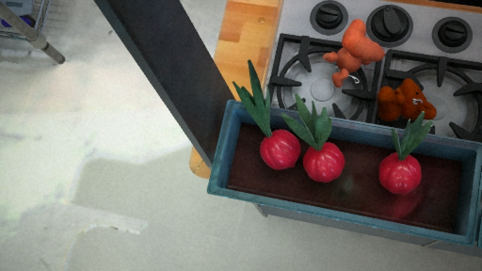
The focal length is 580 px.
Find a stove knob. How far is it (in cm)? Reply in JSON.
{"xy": [390, 29], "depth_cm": 74.5}
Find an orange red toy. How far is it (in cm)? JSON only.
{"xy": [404, 103], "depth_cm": 67.9}
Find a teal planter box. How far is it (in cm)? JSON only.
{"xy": [231, 130], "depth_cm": 61.1}
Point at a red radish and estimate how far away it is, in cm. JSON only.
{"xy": [320, 152], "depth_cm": 58.0}
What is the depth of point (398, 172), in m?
0.56
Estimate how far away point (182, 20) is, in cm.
44.3
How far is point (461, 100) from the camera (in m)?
0.73
